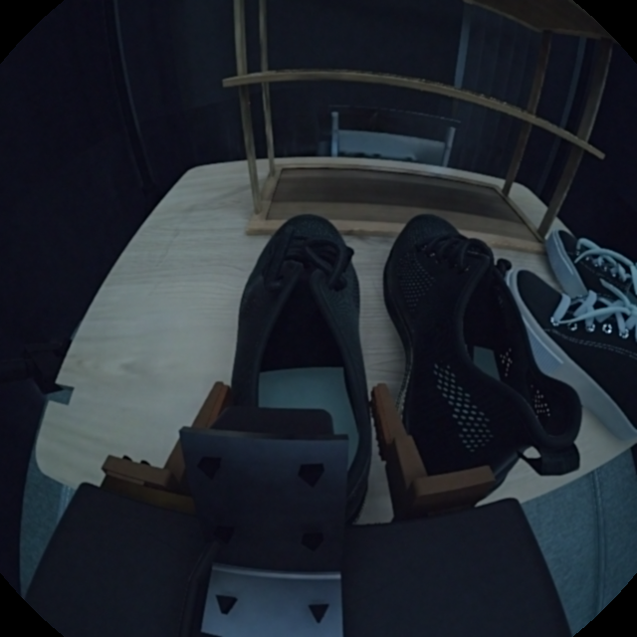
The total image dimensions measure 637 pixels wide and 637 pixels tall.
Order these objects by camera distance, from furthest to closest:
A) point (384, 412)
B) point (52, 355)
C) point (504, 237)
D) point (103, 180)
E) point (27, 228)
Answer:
point (103, 180) > point (27, 228) > point (52, 355) > point (504, 237) > point (384, 412)

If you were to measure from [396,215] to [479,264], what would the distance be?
244 mm

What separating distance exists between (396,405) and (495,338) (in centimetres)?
8.2

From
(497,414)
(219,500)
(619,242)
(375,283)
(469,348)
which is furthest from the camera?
(619,242)

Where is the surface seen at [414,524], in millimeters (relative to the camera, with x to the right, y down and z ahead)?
(23, 50, 53)

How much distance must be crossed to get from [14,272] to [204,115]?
1388 millimetres

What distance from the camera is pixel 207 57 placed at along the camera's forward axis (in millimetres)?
1053

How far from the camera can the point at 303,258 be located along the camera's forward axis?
15.4cm

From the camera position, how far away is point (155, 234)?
33.8 centimetres

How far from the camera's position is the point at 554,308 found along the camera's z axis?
0.657ft

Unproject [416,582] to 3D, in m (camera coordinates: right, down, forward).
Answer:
(0.021, 0.057, 0.039)

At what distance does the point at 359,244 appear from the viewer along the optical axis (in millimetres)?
313

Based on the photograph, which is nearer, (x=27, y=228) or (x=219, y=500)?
(x=219, y=500)

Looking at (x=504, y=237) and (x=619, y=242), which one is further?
(x=619, y=242)

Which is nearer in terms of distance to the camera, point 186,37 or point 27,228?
point 27,228

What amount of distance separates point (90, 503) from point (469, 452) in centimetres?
13.8

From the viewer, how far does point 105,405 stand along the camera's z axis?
0.609ft

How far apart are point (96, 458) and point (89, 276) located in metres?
1.635

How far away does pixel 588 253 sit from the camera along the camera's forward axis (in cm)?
23.0

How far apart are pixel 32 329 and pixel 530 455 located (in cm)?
170.3

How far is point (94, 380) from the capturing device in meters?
0.199

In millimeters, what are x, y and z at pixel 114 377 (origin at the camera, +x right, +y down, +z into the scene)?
(-183, 53, 203)

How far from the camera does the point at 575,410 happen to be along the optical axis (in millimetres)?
63
